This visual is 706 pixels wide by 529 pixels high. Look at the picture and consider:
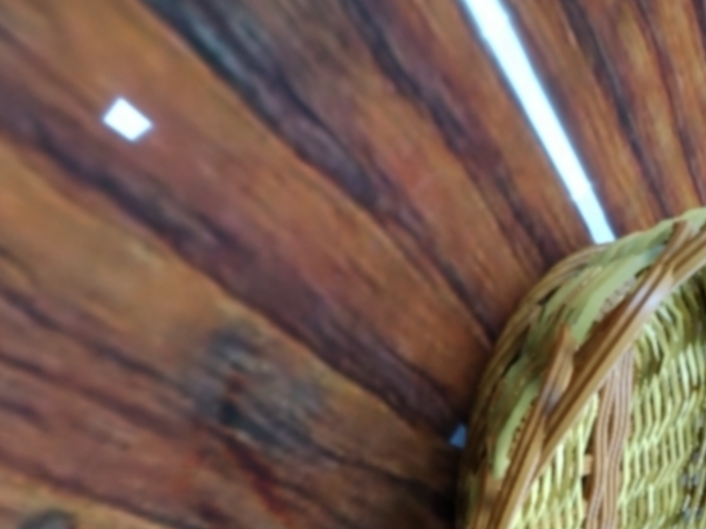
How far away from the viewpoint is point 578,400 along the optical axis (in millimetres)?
67

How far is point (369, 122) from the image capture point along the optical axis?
102mm

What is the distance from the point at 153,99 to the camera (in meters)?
0.091

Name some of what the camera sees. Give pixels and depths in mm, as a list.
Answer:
- yellow wicker basket (563, 372): 76 mm

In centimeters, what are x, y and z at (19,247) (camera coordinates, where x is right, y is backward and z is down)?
(-4.4, -8.9, 0.0)

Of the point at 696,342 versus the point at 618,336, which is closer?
the point at 618,336

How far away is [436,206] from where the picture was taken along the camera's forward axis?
0.359 feet

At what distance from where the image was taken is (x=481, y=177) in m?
0.111

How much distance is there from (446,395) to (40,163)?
85 mm

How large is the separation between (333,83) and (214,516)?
0.285ft

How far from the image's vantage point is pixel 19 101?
87 mm

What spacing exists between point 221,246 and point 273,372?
0.084ft

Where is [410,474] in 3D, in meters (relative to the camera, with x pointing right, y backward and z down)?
(0.016, -0.120, 0.054)

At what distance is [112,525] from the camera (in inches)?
3.87

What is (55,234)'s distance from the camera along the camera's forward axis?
0.295ft
